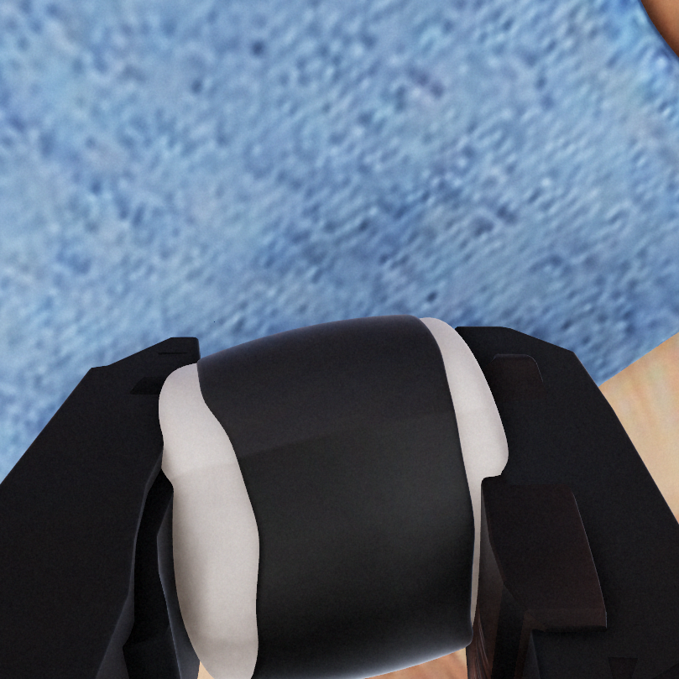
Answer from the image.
Identify whichever of the spot at pixel (x=274, y=573) and the spot at pixel (x=561, y=257) lies farther from the camera.
spot at pixel (x=561, y=257)
Which has the lower depth value, the spot at pixel (x=38, y=429) or the spot at pixel (x=218, y=537)?
spot at pixel (x=218, y=537)
Need depth of the spot at pixel (x=629, y=215) from the camera. In centimetres, please. Round it. Number only.
13
How far off is the spot at pixel (x=30, y=206) from whoever took this picture (centimetres)? Round it. Number only.
11
Report the depth value at the spot at pixel (x=248, y=426). In centimetres, please. Round it. Number only.
9
What is the direct line distance between the spot at pixel (x=629, y=215) and the spot at pixel (x=218, y=537) (centimetres)? Round it. Number only.
7
